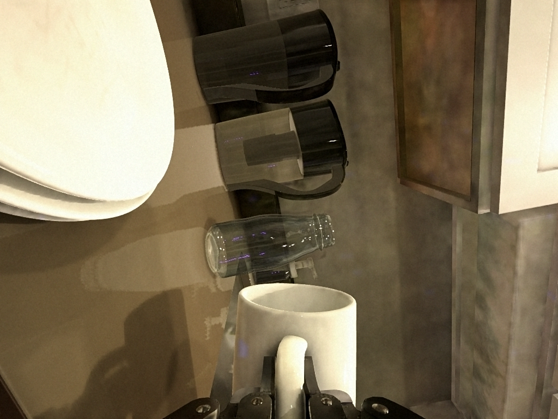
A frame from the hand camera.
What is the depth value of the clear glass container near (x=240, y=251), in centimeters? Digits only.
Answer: 32.2
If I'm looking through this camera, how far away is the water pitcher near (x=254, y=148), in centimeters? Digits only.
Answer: 52.0
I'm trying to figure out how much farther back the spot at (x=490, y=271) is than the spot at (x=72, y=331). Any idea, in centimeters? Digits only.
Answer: 45.7
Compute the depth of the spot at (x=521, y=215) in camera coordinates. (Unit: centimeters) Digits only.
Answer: 48.2
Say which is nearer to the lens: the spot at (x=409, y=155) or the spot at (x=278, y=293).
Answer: spot at (x=278, y=293)
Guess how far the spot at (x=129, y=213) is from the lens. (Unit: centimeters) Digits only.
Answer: 18.3
